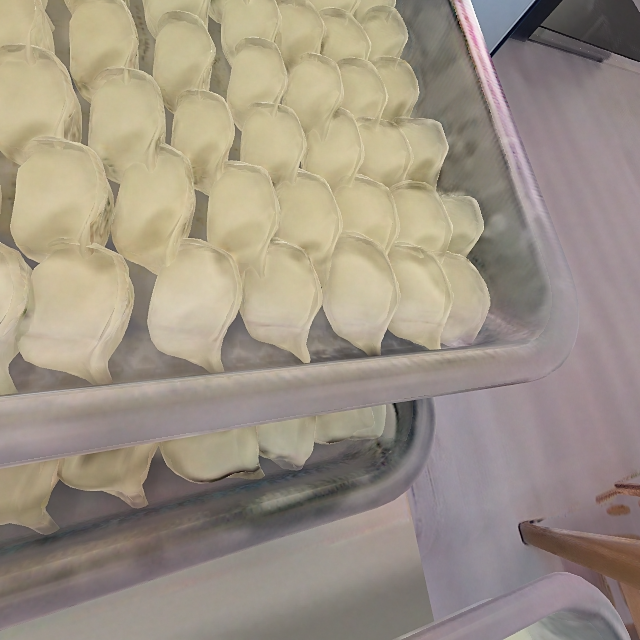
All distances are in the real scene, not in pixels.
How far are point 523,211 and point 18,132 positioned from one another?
197mm

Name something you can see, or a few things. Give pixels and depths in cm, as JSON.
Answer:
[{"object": "raw dumpling", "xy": [391, 33], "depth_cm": 20.4}, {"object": "dumpling rows", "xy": [46, 311], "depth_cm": 10.6}]

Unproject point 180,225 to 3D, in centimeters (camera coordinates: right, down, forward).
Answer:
(-4.6, -3.1, 12.2)

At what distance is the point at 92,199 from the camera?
4.45 inches

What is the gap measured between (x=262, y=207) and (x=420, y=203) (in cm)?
7.6

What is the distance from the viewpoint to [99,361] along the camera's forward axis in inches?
4.16

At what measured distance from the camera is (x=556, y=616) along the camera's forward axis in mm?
177

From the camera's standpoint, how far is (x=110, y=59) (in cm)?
13.6

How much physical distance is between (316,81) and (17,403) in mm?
175

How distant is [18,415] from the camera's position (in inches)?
2.89

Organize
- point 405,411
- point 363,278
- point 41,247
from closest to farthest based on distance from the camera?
point 41,247 → point 363,278 → point 405,411

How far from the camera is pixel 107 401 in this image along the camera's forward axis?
0.080 m

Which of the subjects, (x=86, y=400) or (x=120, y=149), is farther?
(x=120, y=149)

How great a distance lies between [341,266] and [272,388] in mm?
69

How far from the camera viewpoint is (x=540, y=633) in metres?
0.191

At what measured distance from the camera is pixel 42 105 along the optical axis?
118 mm

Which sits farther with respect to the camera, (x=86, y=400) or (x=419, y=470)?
(x=419, y=470)

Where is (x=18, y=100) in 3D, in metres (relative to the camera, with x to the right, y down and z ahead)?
(-0.096, -0.070, 0.119)
